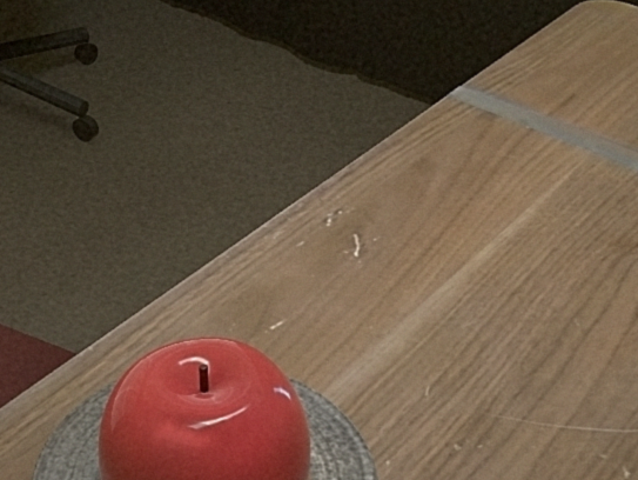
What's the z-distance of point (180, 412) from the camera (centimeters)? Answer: 34.1
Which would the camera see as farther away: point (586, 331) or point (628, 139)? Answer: point (628, 139)
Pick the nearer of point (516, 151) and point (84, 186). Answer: point (516, 151)
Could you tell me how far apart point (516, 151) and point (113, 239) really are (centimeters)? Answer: 143.8
